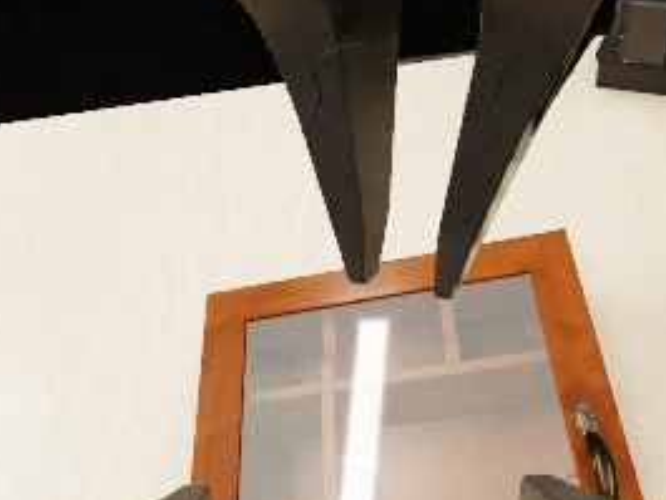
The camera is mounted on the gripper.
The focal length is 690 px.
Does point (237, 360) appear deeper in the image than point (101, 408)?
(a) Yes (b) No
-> b
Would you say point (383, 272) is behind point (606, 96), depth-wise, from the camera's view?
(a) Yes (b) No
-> b
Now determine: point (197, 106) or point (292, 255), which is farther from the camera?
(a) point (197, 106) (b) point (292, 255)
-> a
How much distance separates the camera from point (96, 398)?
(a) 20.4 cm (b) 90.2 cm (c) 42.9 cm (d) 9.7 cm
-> c
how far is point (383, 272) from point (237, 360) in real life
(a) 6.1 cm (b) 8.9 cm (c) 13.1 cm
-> b
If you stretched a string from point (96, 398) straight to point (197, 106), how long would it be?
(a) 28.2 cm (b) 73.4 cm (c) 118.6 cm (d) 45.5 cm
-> a
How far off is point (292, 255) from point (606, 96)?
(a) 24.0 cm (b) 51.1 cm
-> a
